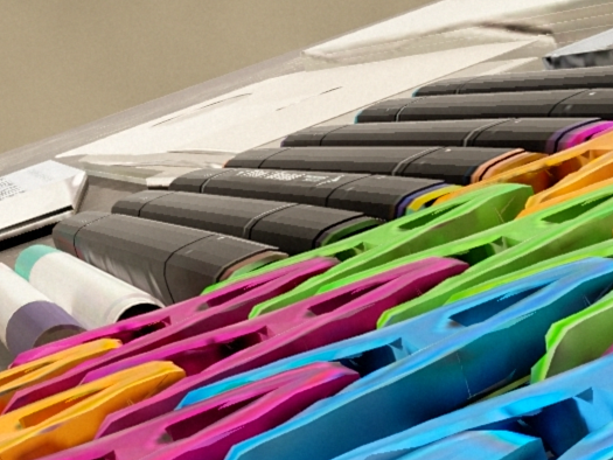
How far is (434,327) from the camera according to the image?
15.3 centimetres

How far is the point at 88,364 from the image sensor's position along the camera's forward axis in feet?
0.632

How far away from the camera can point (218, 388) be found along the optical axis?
0.158m

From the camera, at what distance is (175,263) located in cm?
24.6

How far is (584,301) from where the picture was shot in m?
0.149

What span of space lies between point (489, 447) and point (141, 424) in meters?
0.054

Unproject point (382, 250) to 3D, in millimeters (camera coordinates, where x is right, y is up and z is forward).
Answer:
(11, -3, 201)

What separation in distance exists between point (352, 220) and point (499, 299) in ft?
0.238

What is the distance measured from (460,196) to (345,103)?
0.220 m

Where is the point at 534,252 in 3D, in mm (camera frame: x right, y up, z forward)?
(28, -3, 172)

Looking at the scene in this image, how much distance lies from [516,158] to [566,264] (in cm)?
7.6

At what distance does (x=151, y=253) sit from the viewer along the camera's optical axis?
26.3 cm

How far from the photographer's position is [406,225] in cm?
21.5

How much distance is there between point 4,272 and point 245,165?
0.069m

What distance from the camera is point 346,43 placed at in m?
0.578

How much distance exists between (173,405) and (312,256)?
0.057 metres

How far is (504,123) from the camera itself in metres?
0.268

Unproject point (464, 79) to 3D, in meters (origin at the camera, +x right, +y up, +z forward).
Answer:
(0.041, 0.039, 0.365)
